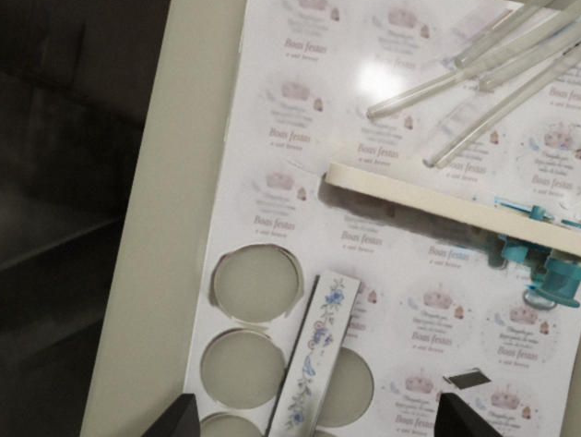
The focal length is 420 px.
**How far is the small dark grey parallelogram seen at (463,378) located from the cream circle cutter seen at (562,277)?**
2.9 inches.

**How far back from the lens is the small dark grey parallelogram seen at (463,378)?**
8.8 inches.

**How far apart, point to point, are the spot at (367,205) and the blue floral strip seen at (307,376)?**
3.8 inches.

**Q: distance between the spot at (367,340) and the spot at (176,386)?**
4.3 inches.

